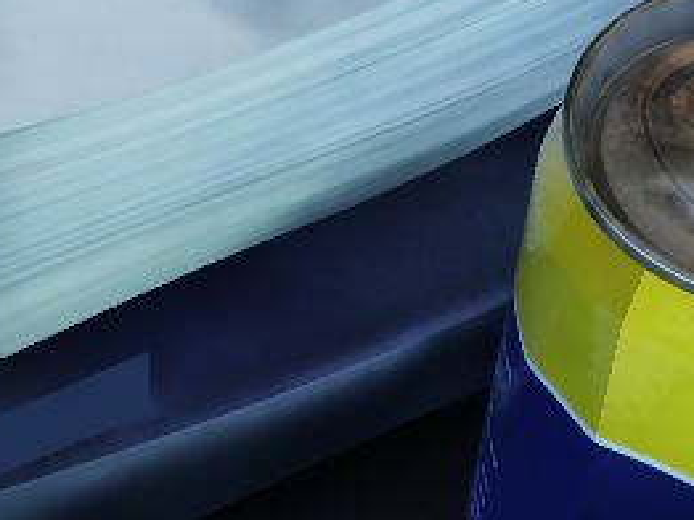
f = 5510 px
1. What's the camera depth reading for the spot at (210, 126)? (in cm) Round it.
Approximately 79 cm.
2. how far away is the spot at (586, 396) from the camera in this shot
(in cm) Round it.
That's 70 cm.
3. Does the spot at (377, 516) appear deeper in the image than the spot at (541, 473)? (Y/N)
Y
